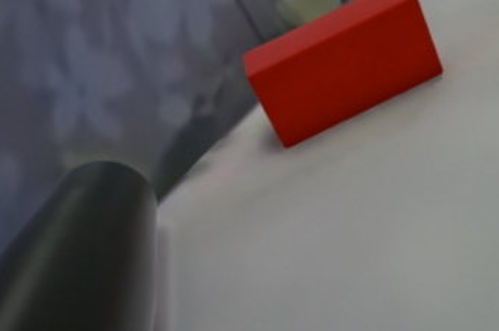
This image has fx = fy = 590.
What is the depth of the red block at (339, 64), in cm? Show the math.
Actual size ≈ 6.1 cm
Endpoints: (260, 103), (427, 22)
Size in pixels = sqrt((427 - 260)^2 + (103 - 22)^2) = 186 px
Distance = focal length * actual size / size in pixels = 590 * 6.1 / 186 = 19.3 cm
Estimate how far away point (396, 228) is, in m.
0.142
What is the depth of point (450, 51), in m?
0.217
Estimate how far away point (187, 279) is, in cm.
16.0
